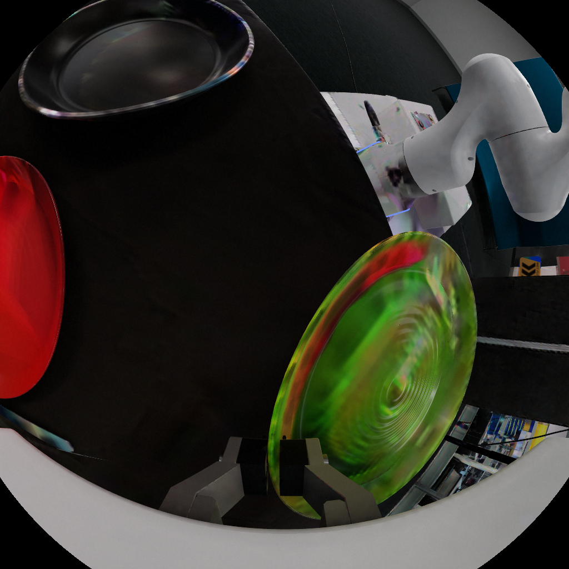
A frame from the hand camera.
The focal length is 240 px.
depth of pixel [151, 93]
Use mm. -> 138mm.
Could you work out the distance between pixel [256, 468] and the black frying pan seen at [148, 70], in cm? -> 29.9cm.
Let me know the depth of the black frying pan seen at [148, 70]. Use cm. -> 13.2cm.
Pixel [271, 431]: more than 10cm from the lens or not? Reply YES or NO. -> NO.
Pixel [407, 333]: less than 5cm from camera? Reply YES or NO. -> NO.
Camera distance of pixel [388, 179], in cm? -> 35.5cm.
